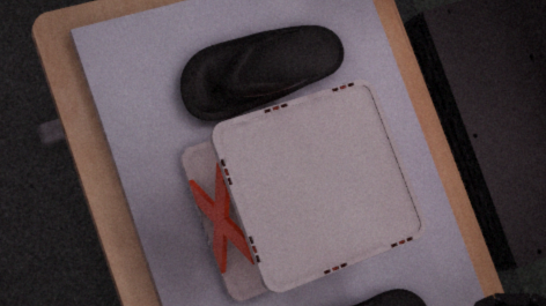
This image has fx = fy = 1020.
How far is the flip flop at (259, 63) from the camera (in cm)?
158.0
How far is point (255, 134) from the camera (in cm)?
139.0
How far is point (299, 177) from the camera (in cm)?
139.8
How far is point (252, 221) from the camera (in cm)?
135.9
